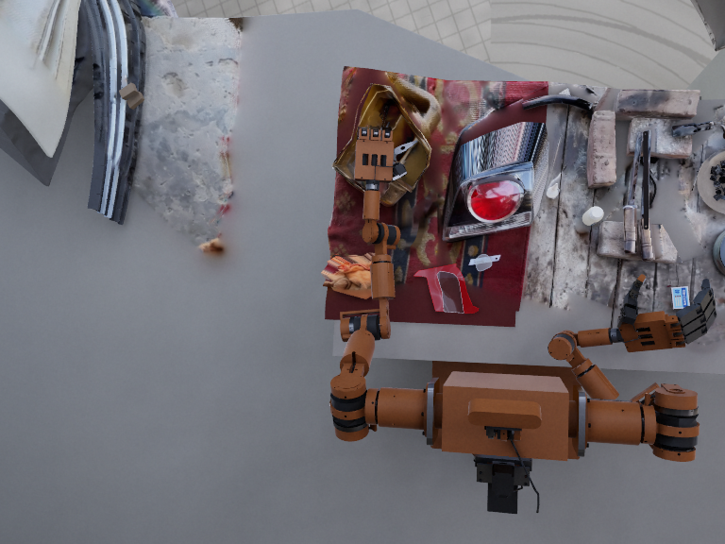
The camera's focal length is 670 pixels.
From where this photo was taken, how far away is the wooden tool handle at pixel (647, 255)?

2.00m

depth from camera for the curved grey strip at pixel (114, 167)

3.25m

Tell me the distance from the viewpoint to the surface at (716, 245).

2.02m

